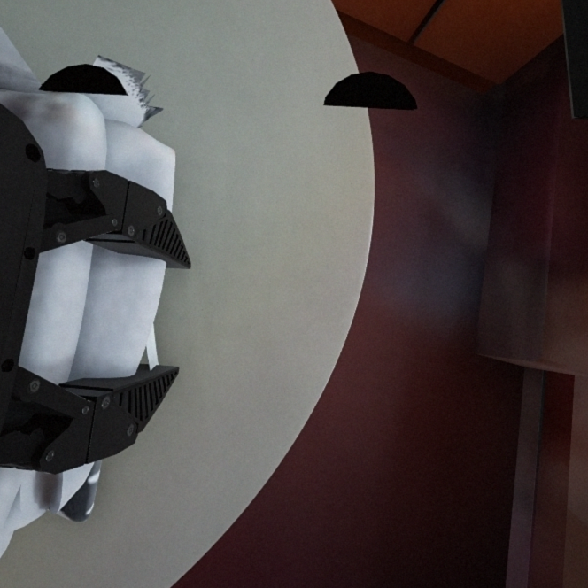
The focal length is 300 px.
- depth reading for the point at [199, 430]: 0.231 m
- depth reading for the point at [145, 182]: 0.167 m
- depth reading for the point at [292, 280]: 0.258 m
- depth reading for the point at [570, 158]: 1.024 m
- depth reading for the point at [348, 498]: 0.983 m
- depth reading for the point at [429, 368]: 1.092 m
